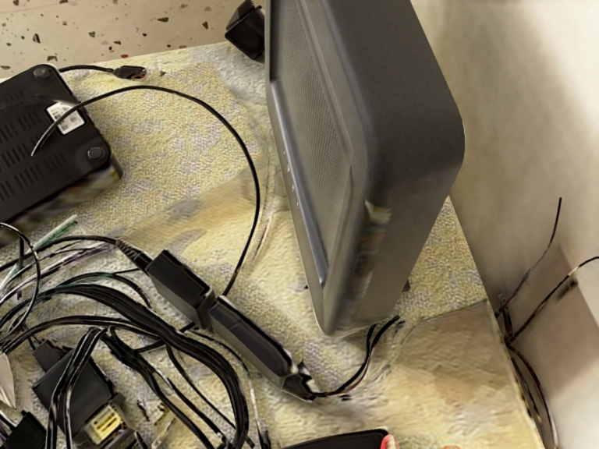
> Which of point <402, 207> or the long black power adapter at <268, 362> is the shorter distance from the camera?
point <402, 207>
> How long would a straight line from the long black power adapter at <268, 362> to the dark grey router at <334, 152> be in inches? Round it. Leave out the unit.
6
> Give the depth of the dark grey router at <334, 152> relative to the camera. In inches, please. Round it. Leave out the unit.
13
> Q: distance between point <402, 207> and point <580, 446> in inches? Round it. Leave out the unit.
8
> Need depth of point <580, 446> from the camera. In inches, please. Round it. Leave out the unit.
15
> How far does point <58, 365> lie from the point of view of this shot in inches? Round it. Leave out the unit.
16
